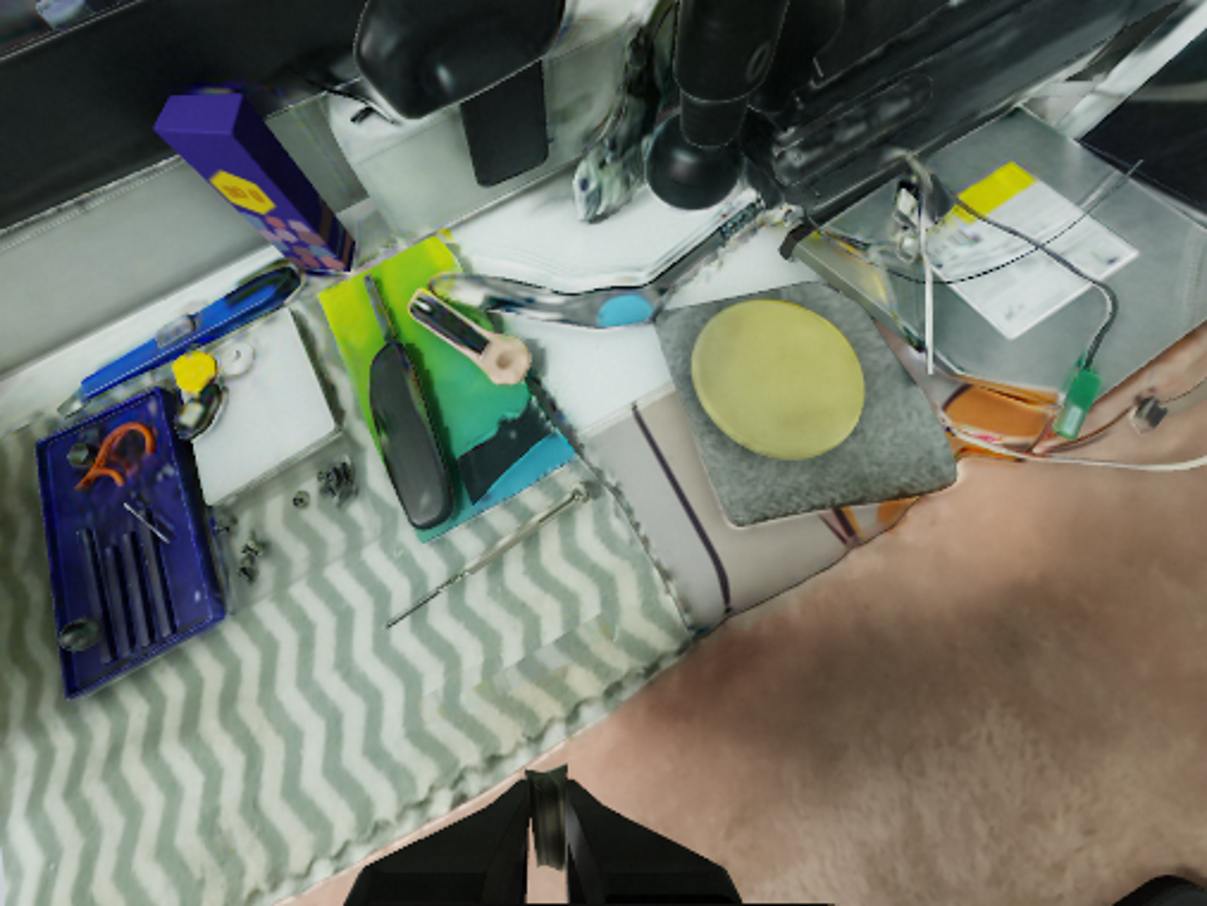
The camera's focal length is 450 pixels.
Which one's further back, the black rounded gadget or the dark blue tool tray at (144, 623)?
It's the dark blue tool tray.
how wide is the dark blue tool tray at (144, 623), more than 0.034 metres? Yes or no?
Yes.
